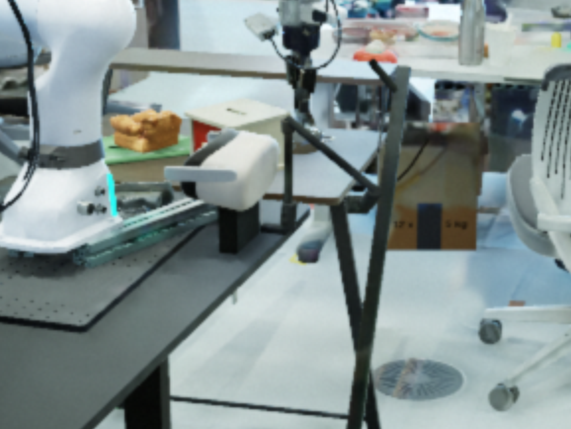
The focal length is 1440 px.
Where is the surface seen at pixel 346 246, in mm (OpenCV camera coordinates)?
(118, 61, 2776)

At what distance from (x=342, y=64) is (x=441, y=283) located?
114.6cm

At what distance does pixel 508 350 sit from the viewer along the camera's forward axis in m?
3.654

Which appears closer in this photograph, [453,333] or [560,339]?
[560,339]

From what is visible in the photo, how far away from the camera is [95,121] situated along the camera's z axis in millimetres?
2277

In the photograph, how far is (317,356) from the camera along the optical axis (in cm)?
364.6

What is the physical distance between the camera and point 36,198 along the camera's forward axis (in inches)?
87.80

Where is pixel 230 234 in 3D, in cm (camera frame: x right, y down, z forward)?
(-8.9, 3.2, 233.7)

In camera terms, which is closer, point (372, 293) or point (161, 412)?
point (161, 412)

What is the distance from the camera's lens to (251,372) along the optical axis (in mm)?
3571

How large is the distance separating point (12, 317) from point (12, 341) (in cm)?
5.9

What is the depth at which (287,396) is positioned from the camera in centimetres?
344.7

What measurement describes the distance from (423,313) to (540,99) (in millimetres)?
951

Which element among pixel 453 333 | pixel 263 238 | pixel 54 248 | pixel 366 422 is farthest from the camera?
pixel 453 333

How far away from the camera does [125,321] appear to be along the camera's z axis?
82.43 inches

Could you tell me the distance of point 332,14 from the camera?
2.735 m

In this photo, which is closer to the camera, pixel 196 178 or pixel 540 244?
pixel 196 178

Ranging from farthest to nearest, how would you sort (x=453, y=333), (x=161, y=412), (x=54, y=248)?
(x=453, y=333)
(x=161, y=412)
(x=54, y=248)

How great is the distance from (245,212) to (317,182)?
385 mm

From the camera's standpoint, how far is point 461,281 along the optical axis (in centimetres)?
408.4

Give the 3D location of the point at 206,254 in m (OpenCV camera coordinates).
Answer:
(-0.128, 0.064, 2.354)

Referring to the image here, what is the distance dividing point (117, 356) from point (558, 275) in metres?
2.361

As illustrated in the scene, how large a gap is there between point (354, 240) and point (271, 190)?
174.4cm
